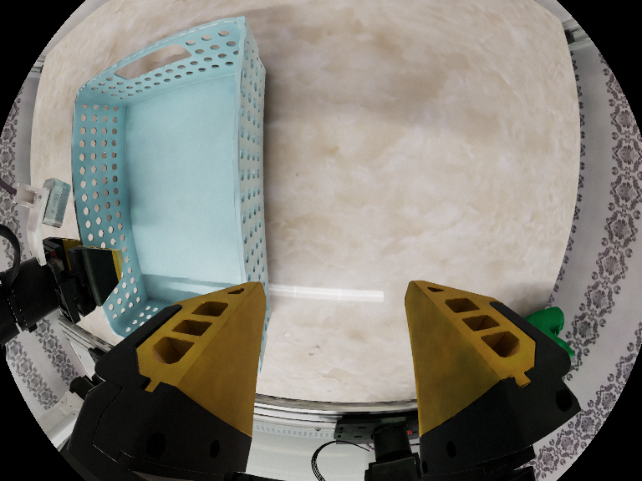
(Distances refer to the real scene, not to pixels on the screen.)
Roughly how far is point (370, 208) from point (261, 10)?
0.25 metres

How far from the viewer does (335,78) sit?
0.18 m

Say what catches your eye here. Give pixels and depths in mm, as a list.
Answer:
- light blue plastic basket (218, 179): 214 mm

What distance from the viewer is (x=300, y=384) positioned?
0.30 meters

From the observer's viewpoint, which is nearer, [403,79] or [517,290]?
[403,79]

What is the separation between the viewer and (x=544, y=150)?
183mm

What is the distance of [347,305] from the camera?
253 millimetres

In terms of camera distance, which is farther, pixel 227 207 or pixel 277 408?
pixel 277 408

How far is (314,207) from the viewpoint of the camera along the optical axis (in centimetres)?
22.2

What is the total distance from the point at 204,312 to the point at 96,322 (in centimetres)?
52.0

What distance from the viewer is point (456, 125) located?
0.621 feet

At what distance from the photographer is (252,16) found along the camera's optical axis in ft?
0.52

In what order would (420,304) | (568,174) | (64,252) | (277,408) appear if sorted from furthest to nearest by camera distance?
(277,408), (568,174), (64,252), (420,304)

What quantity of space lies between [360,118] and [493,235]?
0.658 feet

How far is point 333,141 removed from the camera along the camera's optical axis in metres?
0.20

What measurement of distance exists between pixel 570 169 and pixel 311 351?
45.8 centimetres

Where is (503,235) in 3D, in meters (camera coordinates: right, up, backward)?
(0.221, 0.006, -0.220)

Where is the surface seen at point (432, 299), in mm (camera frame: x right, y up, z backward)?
(37, -20, -69)
